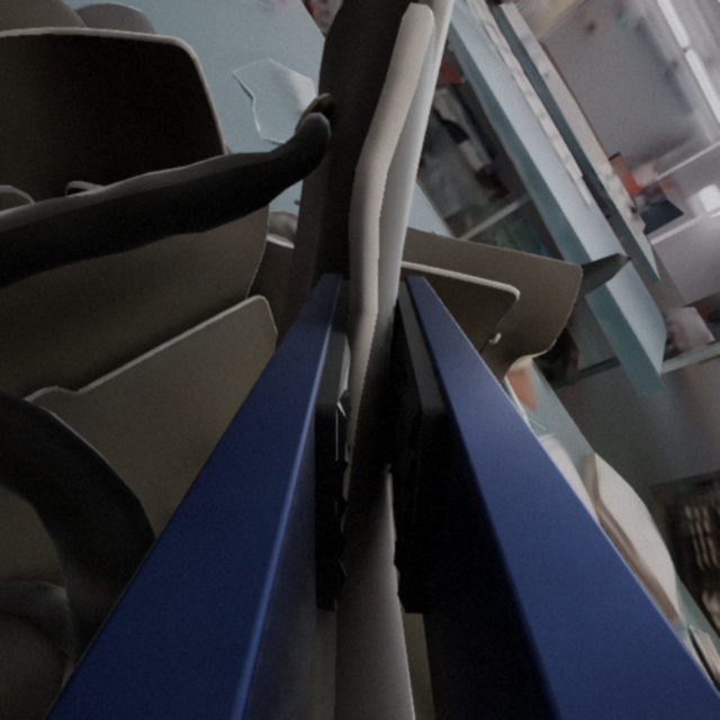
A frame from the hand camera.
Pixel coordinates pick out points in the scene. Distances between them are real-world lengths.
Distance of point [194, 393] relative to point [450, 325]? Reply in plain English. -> Around 247 millimeters.
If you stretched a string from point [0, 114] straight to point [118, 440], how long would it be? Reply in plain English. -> I get 183 millimeters.
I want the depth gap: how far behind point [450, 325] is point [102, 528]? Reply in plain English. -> It's 32 millimeters farther away.
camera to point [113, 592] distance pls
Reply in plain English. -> Point [113, 592] sits about 90 millimeters away.
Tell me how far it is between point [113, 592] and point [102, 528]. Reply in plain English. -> Looks like 12 millimeters.
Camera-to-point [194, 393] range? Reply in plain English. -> 281 millimeters from the camera.
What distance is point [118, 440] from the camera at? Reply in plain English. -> Roughly 252 millimeters.
